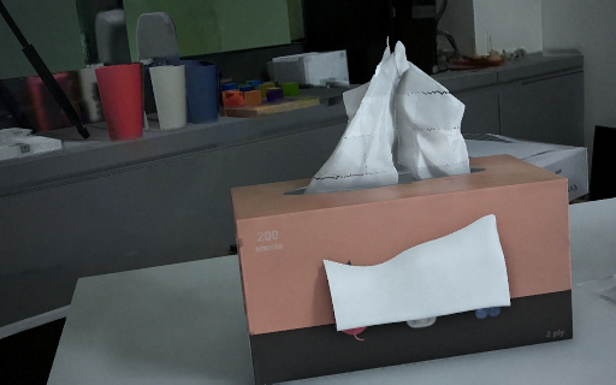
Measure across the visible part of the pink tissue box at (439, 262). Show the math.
Real size ≈ 23.6 cm
Opposite edges: (241, 287), (570, 246)
Size in pixels = √((570 - 241)² + (287 - 246)²) = 332 px
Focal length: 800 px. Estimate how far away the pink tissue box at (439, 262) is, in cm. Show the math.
Distance = focal length · real size / size in pixels = 800 · 23.6 / 332 = 56.9 cm
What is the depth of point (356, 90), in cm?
66.7
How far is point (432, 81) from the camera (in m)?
0.605
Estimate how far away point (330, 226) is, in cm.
54.9
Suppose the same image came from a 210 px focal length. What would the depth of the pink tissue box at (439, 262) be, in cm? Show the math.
Distance = focal length · real size / size in pixels = 210 · 23.6 / 332 = 14.9 cm
